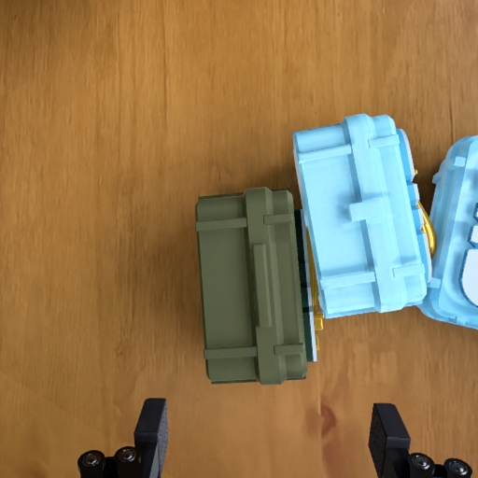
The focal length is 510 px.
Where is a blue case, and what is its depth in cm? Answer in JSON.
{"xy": [369, 274], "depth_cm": 23.8}
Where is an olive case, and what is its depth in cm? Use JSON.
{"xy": [246, 242], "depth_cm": 24.7}
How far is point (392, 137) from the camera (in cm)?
24.0
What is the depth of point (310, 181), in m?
0.247
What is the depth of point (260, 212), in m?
0.245
